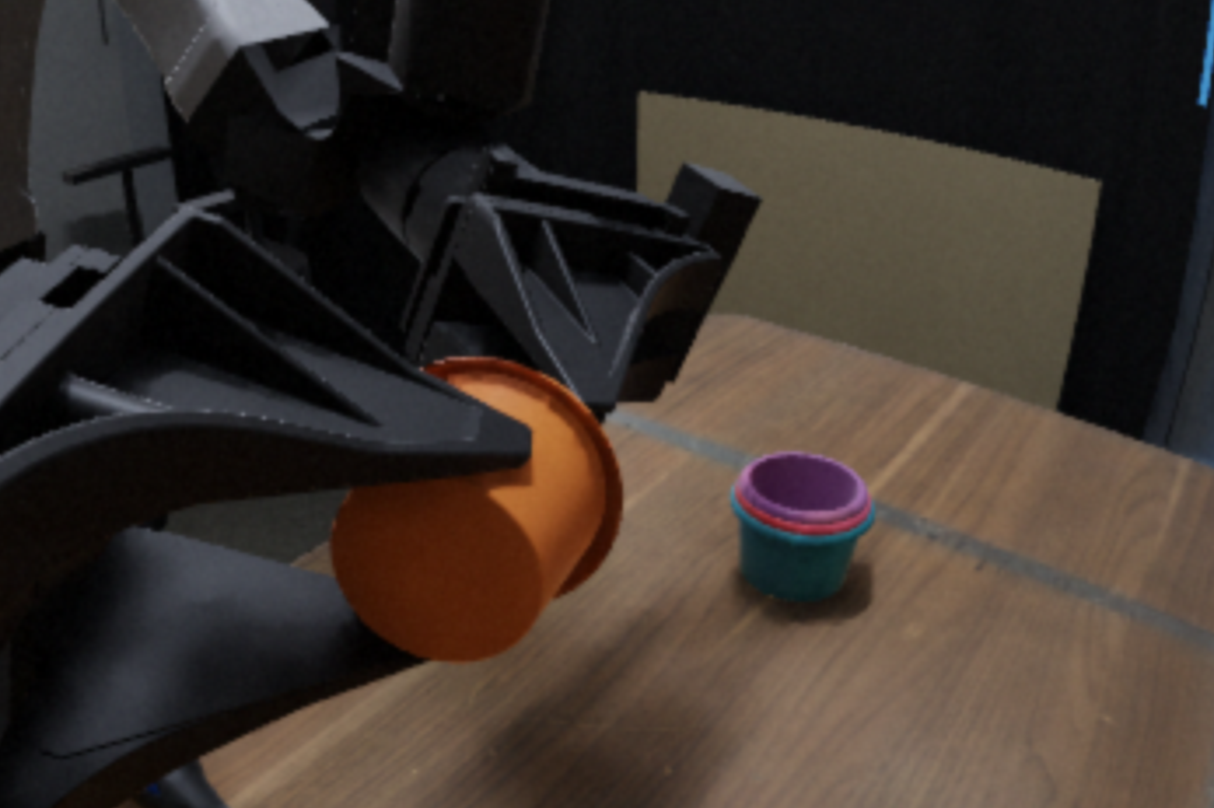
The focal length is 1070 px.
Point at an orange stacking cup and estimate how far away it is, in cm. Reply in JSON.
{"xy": [439, 547], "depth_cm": 20.4}
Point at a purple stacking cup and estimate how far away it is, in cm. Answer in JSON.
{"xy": [764, 480], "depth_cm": 53.8}
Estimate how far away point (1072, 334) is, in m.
1.66
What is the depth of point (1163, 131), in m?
1.41
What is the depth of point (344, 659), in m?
0.22
